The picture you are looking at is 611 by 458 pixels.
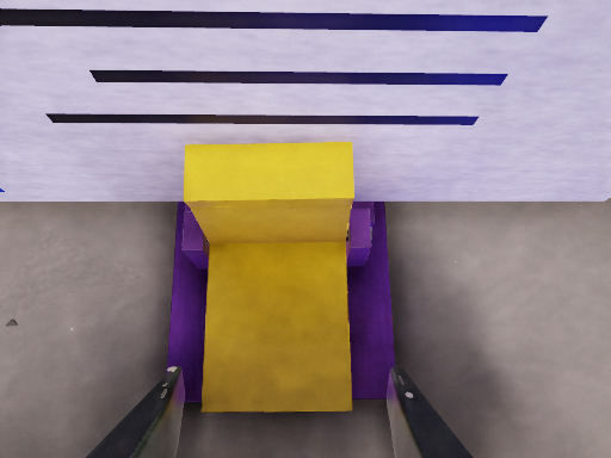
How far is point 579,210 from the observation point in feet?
0.59

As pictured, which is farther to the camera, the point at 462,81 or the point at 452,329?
the point at 452,329

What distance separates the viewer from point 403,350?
167mm

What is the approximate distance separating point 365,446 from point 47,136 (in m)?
0.12

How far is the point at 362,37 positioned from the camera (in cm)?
9.0

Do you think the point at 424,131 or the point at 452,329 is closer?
the point at 424,131

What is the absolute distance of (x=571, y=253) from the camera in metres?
0.18

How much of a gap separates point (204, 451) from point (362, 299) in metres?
0.07

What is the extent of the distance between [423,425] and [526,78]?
0.08 meters

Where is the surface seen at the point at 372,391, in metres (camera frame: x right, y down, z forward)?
(0.020, 0.049, 0.156)

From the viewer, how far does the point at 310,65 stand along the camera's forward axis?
0.318 ft

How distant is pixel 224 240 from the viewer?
149 mm

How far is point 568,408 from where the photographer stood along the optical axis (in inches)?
6.35

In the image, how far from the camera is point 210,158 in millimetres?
123

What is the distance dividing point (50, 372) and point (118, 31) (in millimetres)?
123

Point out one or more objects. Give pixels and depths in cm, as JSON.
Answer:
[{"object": "purple yellow holder", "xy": [254, 278], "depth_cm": 14.8}]

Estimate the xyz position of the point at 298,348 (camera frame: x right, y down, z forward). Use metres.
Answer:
(-0.002, 0.033, 0.142)

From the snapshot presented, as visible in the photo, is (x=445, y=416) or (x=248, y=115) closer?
(x=248, y=115)
